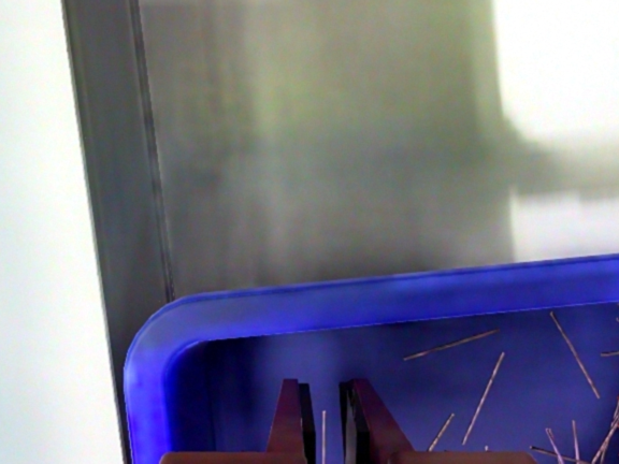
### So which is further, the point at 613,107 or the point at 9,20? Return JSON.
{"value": "point at 9,20"}

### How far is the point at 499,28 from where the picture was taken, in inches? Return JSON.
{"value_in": 8.3}

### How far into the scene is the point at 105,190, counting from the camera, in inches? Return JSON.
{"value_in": 7.4}

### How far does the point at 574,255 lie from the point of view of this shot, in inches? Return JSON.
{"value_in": 8.5}

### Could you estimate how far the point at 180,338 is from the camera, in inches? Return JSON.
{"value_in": 6.7}

